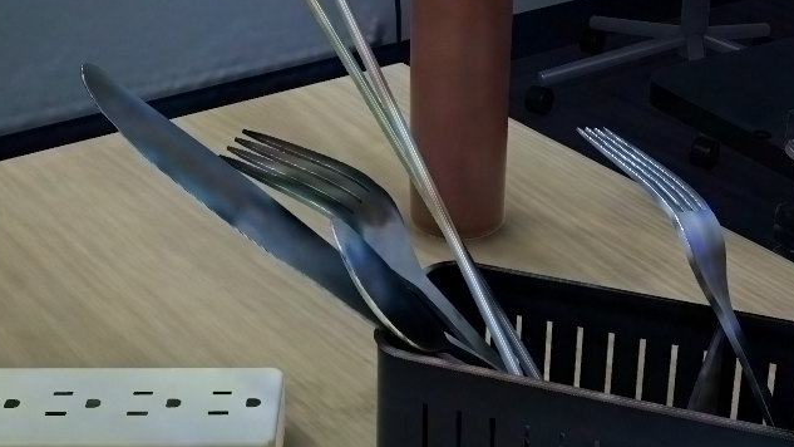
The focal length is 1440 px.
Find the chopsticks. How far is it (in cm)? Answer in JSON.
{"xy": [497, 329], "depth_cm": 43.4}
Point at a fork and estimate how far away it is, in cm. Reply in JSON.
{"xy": [664, 187], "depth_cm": 43.1}
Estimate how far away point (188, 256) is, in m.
0.676
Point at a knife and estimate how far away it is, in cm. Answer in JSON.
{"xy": [188, 160], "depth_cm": 39.2}
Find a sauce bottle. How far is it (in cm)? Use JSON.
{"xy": [478, 42], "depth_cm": 66.1}
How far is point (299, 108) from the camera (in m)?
0.846
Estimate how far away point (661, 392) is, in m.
0.445
